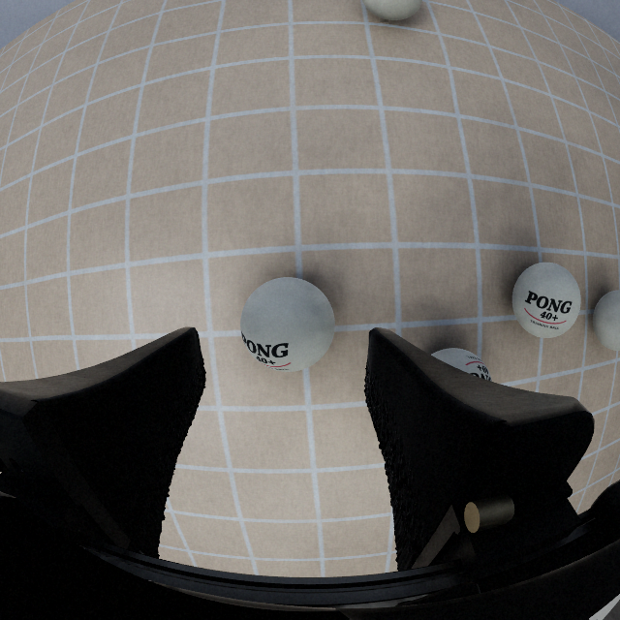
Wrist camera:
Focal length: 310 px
More than 8 cm between the camera and the white table tennis ball at pixel [289, 322]? Answer: yep
In this picture, how far from the camera is the point at [604, 480], in centimeters? Round it. Answer: 16
Please report the distance between the lens and the point at [251, 410]. I need it in centimeters. Round it. Answer: 15
